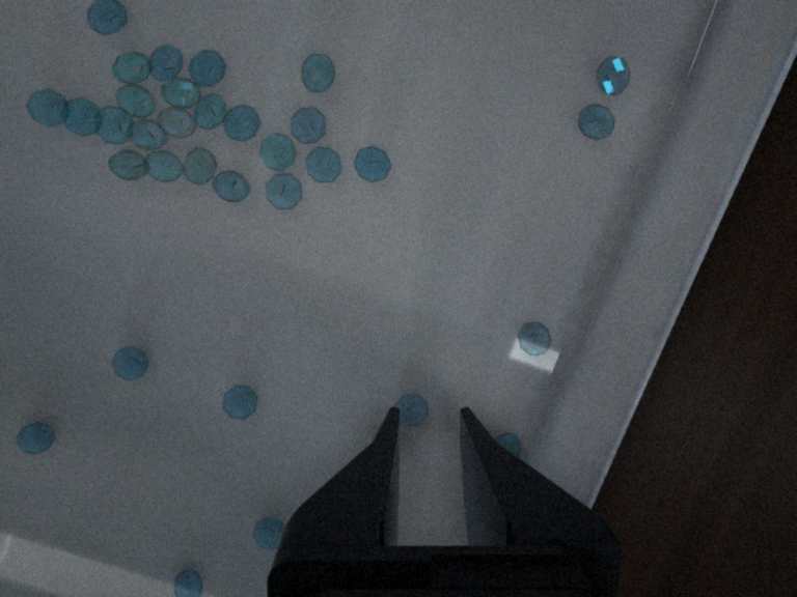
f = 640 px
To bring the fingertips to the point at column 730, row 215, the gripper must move 9.5 centimetres to the right, 6.7 centimetres up and 0.9 centimetres forward.
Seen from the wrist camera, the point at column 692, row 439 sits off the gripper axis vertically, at 0.9 centimetres down.
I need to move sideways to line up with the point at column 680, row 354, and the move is 8.3 centimetres to the right.
